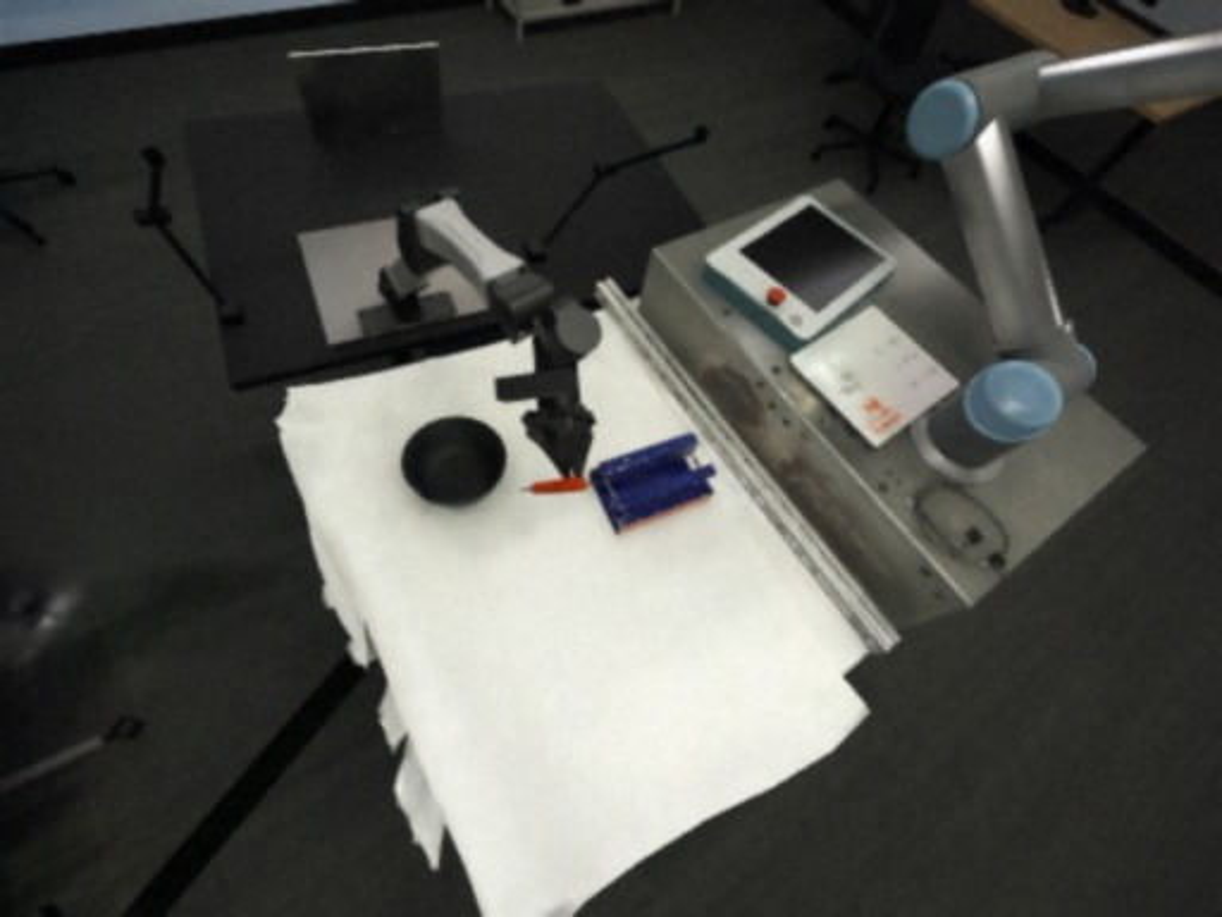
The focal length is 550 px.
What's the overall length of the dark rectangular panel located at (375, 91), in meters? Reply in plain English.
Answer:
Around 0.327m, longest side.
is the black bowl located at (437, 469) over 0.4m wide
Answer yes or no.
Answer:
No
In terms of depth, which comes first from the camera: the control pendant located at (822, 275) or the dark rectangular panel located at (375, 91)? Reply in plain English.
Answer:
The control pendant is closer to the camera.
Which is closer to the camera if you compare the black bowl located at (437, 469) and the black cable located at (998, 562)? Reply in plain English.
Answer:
The black cable is closest.
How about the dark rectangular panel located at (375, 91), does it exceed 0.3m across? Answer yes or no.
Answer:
No
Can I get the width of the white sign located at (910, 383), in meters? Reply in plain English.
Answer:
Best guess: 0.200m.
